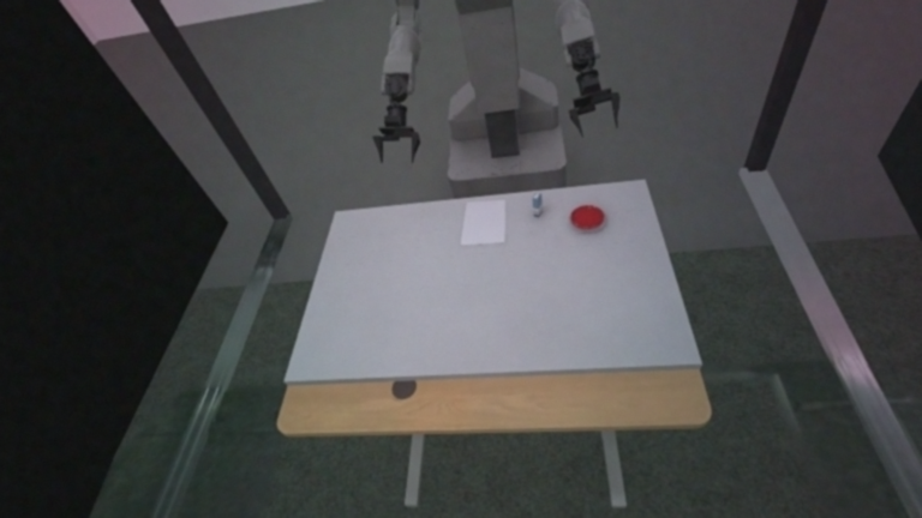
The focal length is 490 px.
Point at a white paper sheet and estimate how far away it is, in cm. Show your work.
Pixel: (476, 224)
Opposite edges: (463, 222), (505, 222)
Size in pixels = 505 - 463 = 42 px
True size ≈ 10.3 cm
Depth = focal length * true size / size in pixels = 490 * 10.3 / 42 = 120.2 cm
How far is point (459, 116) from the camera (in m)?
2.137
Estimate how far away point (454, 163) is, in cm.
212.4
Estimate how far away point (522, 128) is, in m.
2.160
